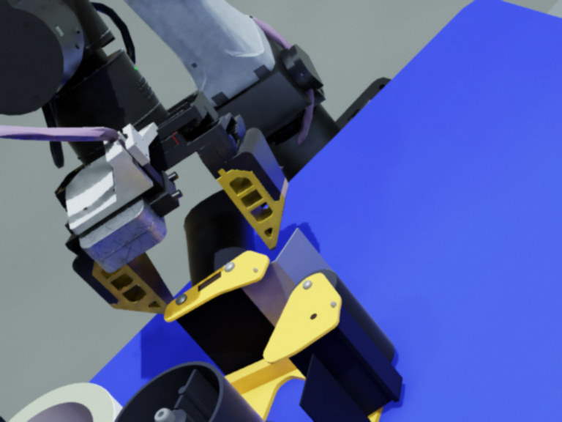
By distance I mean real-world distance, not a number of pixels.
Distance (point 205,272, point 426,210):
13 cm
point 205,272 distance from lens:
106 cm
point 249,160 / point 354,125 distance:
17 cm
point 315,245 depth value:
111 cm
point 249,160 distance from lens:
102 cm
